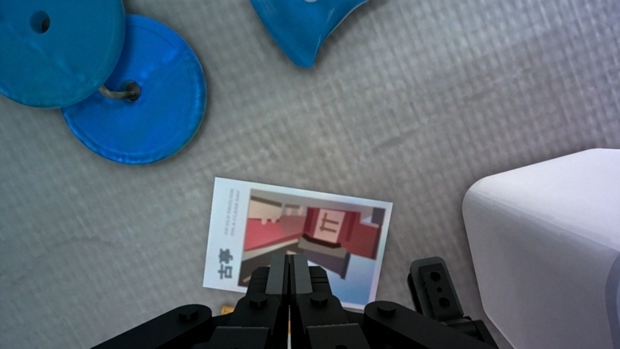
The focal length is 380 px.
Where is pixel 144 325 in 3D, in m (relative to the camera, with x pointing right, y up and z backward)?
(-0.042, -0.038, -0.096)

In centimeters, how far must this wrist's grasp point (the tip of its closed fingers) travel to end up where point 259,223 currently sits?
16.4

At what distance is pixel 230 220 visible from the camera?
12.09 inches

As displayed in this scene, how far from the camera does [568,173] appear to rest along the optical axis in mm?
246

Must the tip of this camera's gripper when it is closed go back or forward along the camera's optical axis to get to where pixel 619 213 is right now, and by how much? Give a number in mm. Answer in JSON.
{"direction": "forward", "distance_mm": 21}

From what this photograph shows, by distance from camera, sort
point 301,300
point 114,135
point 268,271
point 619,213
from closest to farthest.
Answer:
point 301,300, point 268,271, point 619,213, point 114,135

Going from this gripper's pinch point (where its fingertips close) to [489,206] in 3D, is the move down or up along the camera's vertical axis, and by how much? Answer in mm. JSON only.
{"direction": "up", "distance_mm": 21}

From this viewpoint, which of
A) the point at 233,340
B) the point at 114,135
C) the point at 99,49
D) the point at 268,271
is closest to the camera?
the point at 233,340

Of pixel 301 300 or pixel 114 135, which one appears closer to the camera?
pixel 301 300

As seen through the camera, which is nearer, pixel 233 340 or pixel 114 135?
pixel 233 340

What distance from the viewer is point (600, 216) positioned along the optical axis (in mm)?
171

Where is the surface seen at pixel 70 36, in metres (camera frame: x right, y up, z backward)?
(-0.167, 0.096, -0.265)

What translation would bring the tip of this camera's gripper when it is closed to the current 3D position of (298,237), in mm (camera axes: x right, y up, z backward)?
(-2, -9, -163)

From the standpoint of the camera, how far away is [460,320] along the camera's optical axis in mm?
208

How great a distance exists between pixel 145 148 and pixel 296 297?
0.218 m

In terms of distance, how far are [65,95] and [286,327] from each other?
0.245 meters

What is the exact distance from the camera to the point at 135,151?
0.948 feet

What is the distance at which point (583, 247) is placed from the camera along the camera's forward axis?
166mm

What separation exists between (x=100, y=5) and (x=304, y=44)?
0.468 feet

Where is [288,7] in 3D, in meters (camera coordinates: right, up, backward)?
(-0.015, 0.117, -0.268)

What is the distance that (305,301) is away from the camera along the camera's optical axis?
10.9 centimetres

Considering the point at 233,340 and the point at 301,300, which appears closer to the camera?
the point at 233,340

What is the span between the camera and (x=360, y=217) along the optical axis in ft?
1.009

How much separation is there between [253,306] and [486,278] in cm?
23.7

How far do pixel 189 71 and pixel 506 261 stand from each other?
0.253m

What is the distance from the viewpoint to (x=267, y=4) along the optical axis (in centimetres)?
27.1

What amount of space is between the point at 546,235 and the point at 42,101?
32.9 centimetres
